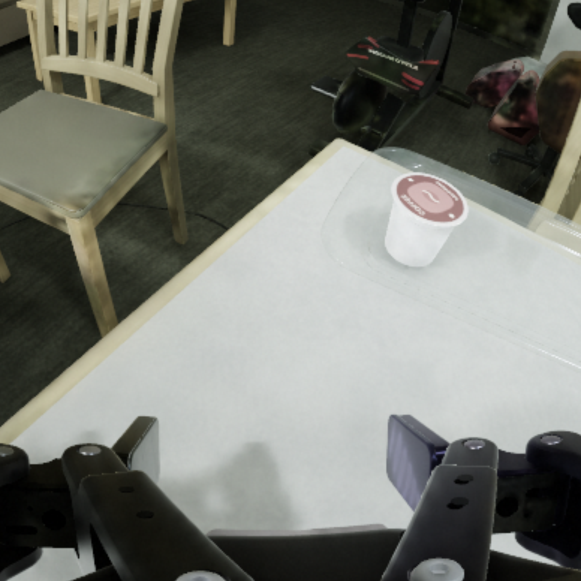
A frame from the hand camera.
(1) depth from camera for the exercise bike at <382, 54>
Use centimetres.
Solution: 128.5 cm
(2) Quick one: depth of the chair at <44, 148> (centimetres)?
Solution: 81.4 cm
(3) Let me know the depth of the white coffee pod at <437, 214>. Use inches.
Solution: 10.3 in
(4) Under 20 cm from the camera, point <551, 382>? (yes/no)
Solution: no
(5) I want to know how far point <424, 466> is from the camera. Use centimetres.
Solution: 10.7 cm
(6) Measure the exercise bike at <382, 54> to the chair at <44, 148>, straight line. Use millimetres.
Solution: 1031 mm
